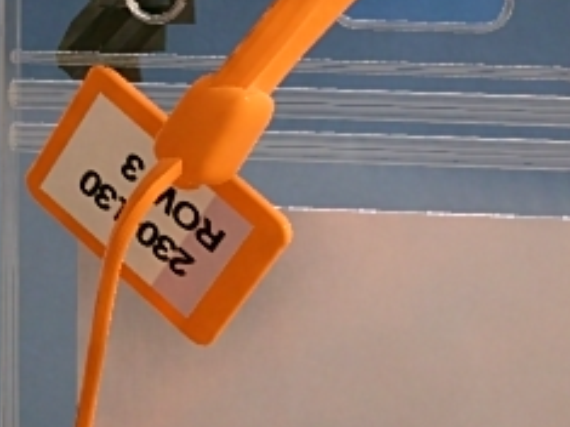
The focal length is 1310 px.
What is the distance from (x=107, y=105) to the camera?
100 mm

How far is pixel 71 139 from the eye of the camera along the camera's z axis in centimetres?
10.3

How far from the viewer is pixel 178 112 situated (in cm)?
9.2

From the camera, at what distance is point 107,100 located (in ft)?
0.329

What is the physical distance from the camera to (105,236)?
0.332 feet

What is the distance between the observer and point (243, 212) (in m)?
0.095

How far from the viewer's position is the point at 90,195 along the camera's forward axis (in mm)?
102

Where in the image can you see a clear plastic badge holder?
[369,306]

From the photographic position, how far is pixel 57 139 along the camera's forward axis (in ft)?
0.342
